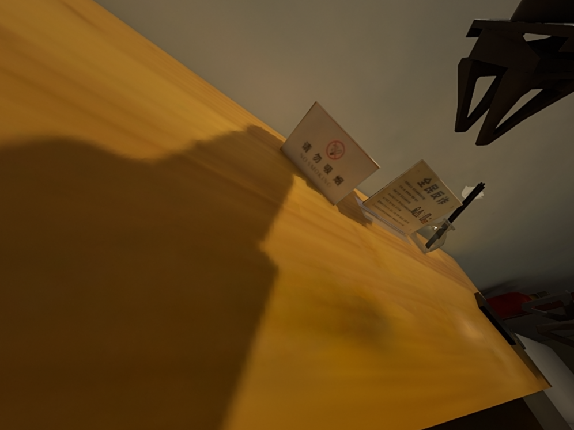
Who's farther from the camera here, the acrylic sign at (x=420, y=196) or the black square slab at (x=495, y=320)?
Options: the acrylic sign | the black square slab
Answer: the black square slab
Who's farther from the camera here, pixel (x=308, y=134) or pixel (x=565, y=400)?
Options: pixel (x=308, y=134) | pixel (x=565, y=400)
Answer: pixel (x=565, y=400)
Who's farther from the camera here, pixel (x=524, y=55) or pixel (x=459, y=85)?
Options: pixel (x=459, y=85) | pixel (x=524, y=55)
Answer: pixel (x=459, y=85)
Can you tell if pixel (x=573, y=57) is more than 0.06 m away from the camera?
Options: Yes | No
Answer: Yes
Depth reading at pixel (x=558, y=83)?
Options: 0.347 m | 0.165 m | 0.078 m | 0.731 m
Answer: 0.165 m
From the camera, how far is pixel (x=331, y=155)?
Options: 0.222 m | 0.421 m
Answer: 0.222 m
